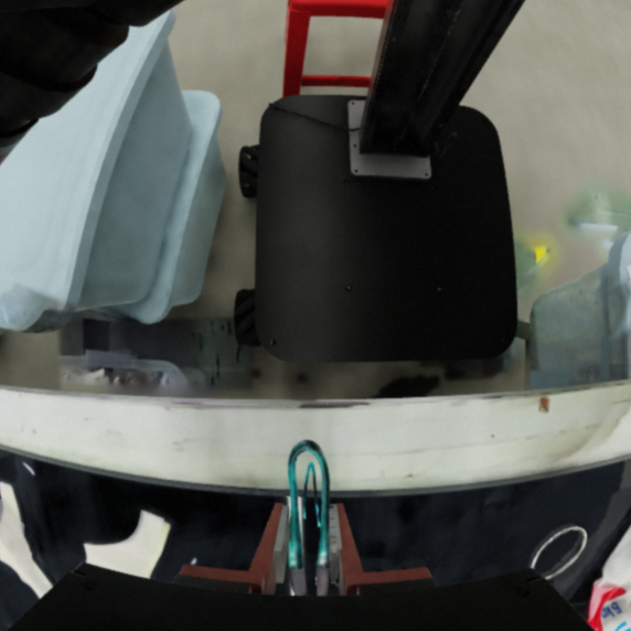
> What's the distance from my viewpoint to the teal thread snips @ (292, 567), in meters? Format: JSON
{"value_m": 0.155}
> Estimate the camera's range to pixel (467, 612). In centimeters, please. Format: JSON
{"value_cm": 6.4}
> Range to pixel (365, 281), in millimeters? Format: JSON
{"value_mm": 707}
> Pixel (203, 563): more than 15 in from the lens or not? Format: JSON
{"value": false}
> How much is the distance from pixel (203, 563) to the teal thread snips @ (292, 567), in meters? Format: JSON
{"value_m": 0.100}
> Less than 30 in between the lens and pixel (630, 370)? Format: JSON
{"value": true}
